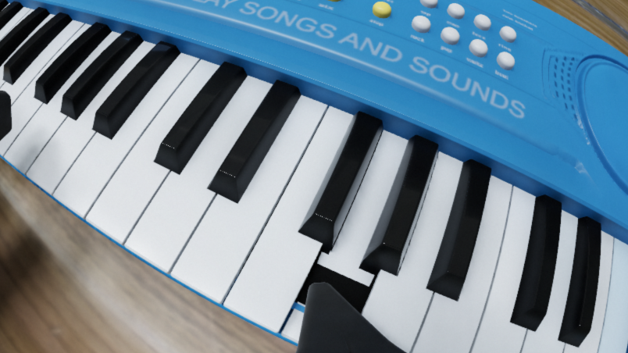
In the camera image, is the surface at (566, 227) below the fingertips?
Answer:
no
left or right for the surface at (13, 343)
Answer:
left
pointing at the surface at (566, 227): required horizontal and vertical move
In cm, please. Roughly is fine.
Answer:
right: 8 cm and up: 1 cm
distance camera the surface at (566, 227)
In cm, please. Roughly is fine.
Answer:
9 cm
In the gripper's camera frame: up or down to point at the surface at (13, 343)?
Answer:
down
